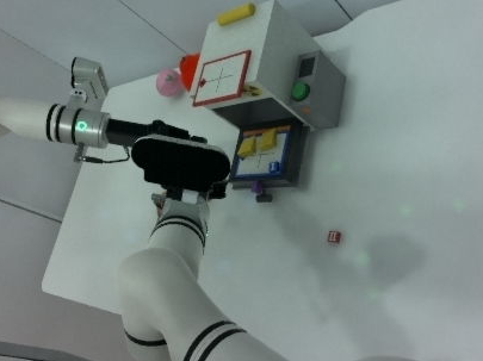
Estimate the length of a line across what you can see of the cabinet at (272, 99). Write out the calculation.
Physical size ~ 27.8 cm
Edges: (231, 9), (303, 165)
Apparent size = sqrt((303 - 231)**2 + (165 - 9)**2) = 172 px
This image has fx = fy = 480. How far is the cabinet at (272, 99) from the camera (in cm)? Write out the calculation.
Distance from the camera = focal length * physical size / apparent size = 480 * 27.8 / 172 = 77.6 cm
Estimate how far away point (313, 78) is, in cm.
73.3
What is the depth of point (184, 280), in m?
0.357
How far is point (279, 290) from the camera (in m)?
0.734
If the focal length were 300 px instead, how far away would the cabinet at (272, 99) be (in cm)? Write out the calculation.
Distance from the camera = focal length * physical size / apparent size = 300 * 27.8 / 172 = 48.5 cm
